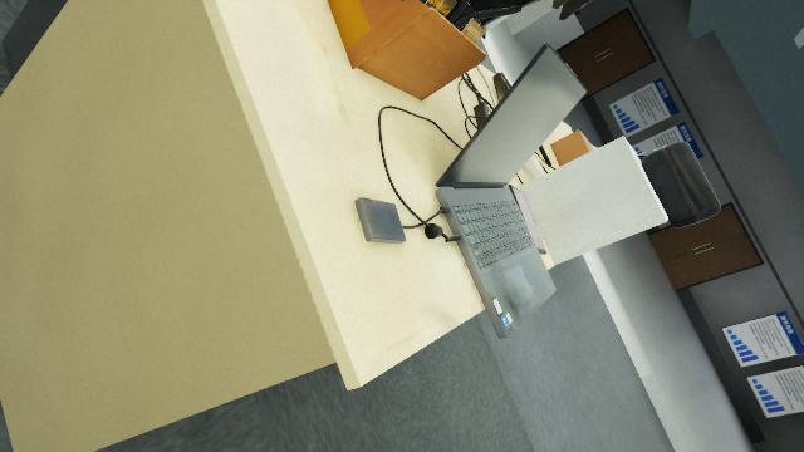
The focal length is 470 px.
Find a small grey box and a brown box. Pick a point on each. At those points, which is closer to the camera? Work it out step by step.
Small grey box: pixel (386, 231), depth ≈ 52.5 cm
Brown box: pixel (388, 43), depth ≈ 63.6 cm
Compare the depths: 52.5 < 63.6
Closer to the camera: small grey box
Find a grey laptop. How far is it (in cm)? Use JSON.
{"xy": [504, 269], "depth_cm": 76.7}
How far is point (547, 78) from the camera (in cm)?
69.2
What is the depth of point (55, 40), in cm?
62.5
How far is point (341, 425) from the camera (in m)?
1.353
